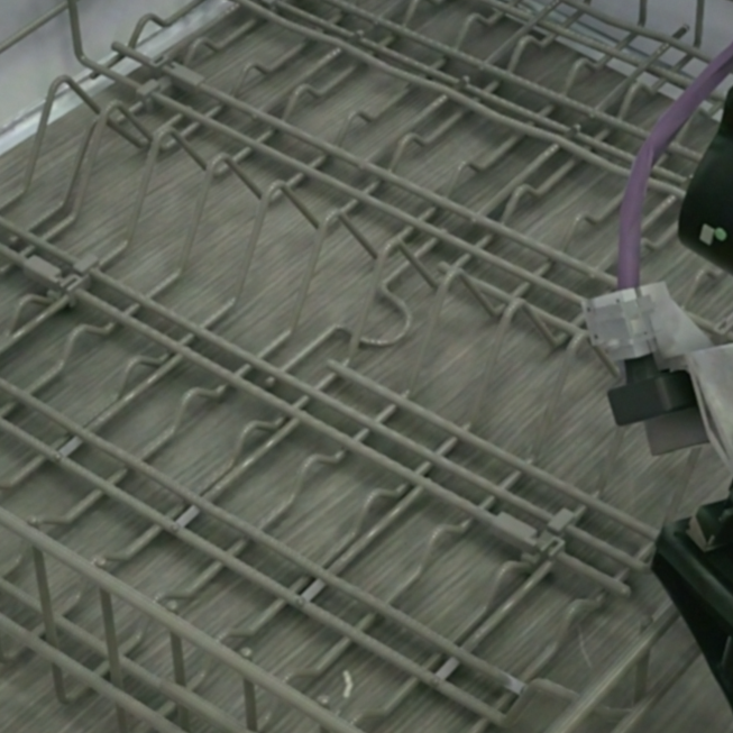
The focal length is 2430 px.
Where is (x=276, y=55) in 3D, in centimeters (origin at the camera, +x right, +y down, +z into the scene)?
(-4.0, -13.9, 108.7)

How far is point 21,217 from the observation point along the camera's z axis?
1012 millimetres

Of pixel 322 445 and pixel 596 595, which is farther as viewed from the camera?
pixel 322 445

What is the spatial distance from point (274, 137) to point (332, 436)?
0.20 metres

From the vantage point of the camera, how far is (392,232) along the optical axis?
997 millimetres

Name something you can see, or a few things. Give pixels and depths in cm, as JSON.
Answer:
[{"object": "grey dish rack", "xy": [158, 86], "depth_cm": 105.5}]

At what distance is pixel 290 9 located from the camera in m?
1.09

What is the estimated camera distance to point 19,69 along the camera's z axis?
1.08 meters

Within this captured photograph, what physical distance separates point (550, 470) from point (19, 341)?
219mm

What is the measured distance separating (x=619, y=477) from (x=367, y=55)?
0.26 metres

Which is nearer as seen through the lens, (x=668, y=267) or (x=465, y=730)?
(x=465, y=730)

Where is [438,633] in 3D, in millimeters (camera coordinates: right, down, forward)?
(25, 93, 844)

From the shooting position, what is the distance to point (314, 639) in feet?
2.77

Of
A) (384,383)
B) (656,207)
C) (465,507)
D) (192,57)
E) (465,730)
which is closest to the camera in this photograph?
(465,730)

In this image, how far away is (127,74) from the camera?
1.08m

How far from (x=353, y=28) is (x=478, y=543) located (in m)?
0.32

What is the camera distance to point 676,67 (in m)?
1.05

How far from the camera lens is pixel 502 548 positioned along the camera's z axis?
0.87m
